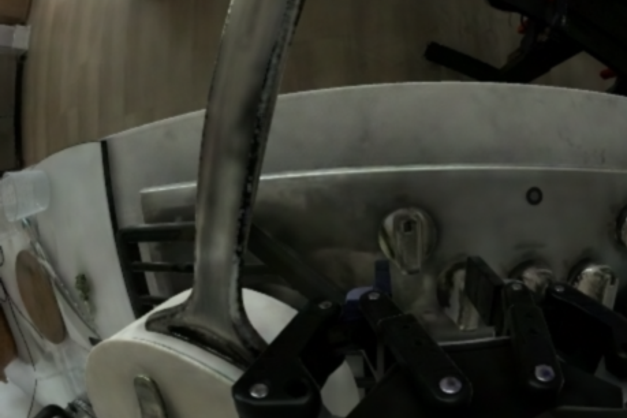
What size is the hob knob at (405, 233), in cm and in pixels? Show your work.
Actual size ≈ 4.5 cm
Endpoints: (388, 212), (426, 258)
Size in the image = √((426 − 388)² + (258 − 212)²) = 60 px
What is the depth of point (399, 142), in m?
0.249
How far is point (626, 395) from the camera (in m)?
0.066
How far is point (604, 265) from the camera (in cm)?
21.1
